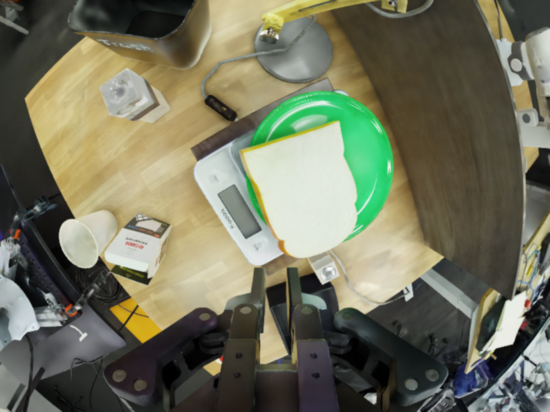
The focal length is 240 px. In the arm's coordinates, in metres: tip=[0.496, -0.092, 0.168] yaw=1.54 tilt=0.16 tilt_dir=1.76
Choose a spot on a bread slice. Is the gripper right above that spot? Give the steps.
Bread slice: at (310, 197)
Going straight down, the gripper lands at: (257, 217)
Gap right in the picture ≈ 0.050 m
Gap up in the picture ≈ 0.033 m
Picture right, in the arm's axes = (cos(yaw), sin(yaw)) = (cos(1.54), sin(1.54)) = (0.031, 1.000)
Picture up, in the arm's axes = (-sin(yaw), cos(yaw)) = (-1.000, 0.031)
Move = gap right · picture right + gap up · picture up = 0.050 · (0.031, 1.000) + 0.033 · (-1.000, 0.031) = (-0.031, 0.051) m
New position = tip + move = (0.496, -0.092) + (-0.031, 0.051) = (0.465, -0.041) m
Distance to move = √((-0.031)² + 0.051²) = 0.060 m
Lined up (within 0.02 m)? 0.060 ≥ 0.02, so no
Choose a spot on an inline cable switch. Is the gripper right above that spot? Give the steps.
Inline cable switch: at (218, 107)
Going straight down, the gripper lands at: (257, 217)
Gap right in the picture ≈ -0.053 m
Gap up in the picture ≈ 0.148 m
Picture right, in the arm's axes = (cos(yaw), sin(yaw)) = (cos(1.54), sin(1.54)) = (0.031, 1.000)
Picture up, in the arm's axes = (-sin(yaw), cos(yaw)) = (-1.000, 0.031)
Move = gap right · picture right + gap up · picture up = -0.053 · (0.031, 1.000) + 0.148 · (-1.000, 0.031) = (-0.150, -0.048) m
New position = tip + move = (0.496, -0.092) + (-0.150, -0.048) = (0.346, -0.140) m
Distance to move = √((-0.150)² + (-0.048)²) = 0.157 m
Lined up (within 0.02 m)? 0.157 ≥ 0.02, so no
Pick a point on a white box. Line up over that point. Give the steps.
White box: at (129, 255)
Going straight down, the gripper lands at: (257, 217)
Gap right in the picture ≈ -0.185 m
Gap up in the picture ≈ -0.058 m
Picture right, in the arm's axes = (cos(yaw), sin(yaw)) = (cos(1.54), sin(1.54)) = (0.031, 1.000)
Picture up, in the arm's axes = (-sin(yaw), cos(yaw)) = (-1.000, 0.031)
Move = gap right · picture right + gap up · picture up = -0.185 · (0.031, 1.000) + (-0.058) · (-1.000, 0.031) = (0.052, -0.187) m
New position = tip + move = (0.496, -0.092) + (0.052, -0.187) = (0.548, -0.279) m
Distance to move = √(0.052² + (-0.187)²) = 0.194 m
Lined up before the move (within 0.02 m)? 0.194 ≥ 0.02, so no
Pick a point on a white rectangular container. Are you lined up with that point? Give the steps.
White rectangular container: at (319, 267)
Going straight down, the gripper lands at: (257, 217)
Gap right in the picture ≈ 0.115 m
Gap up in the picture ≈ -0.128 m
Picture right, in the arm's axes = (cos(yaw), sin(yaw)) = (cos(1.54), sin(1.54)) = (0.031, 1.000)
Picture up, in the arm's axes = (-sin(yaw), cos(yaw)) = (-1.000, 0.031)
Move = gap right · picture right + gap up · picture up = 0.115 · (0.031, 1.000) + (-0.128) · (-1.000, 0.031) = (0.132, 0.111) m
New position = tip + move = (0.496, -0.092) + (0.132, 0.111) = (0.628, 0.019) m
Distance to move = √(0.132² + 0.111²) = 0.172 m
Lined up (within 0.02 m)? 0.172 ≥ 0.02, so no
